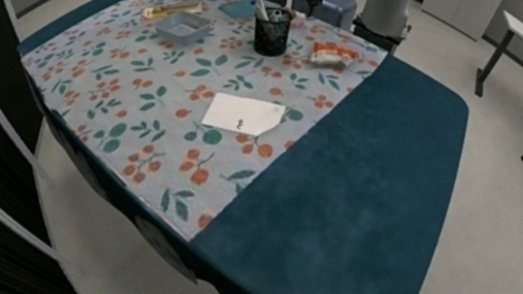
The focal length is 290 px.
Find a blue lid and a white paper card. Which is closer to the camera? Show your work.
Blue lid: pixel (246, 8), depth ~ 79.0 cm
White paper card: pixel (242, 116), depth ~ 52.9 cm
Depths: 52.9 < 79.0
Closer to the camera: white paper card
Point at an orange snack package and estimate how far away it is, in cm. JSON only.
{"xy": [327, 51], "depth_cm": 65.2}
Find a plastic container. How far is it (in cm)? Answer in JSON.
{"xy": [178, 31], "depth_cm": 68.2}
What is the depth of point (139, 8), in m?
0.762
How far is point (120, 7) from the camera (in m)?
0.766
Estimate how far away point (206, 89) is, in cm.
56.3
